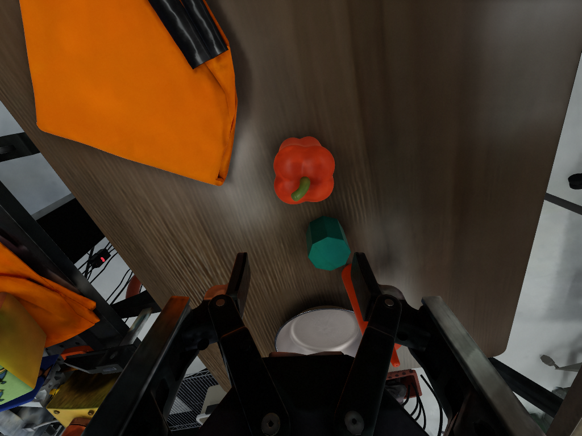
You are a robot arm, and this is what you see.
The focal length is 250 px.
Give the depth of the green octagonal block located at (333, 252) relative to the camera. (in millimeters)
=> 230 mm
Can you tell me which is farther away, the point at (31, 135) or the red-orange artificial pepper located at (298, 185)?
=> the point at (31, 135)
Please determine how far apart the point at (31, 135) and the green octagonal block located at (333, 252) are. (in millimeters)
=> 287 mm
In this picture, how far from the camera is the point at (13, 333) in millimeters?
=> 255 mm
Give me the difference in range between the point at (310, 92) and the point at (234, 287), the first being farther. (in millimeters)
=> 68 mm
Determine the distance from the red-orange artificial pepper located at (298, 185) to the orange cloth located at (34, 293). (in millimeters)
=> 329 mm
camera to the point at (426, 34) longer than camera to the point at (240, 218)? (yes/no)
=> no
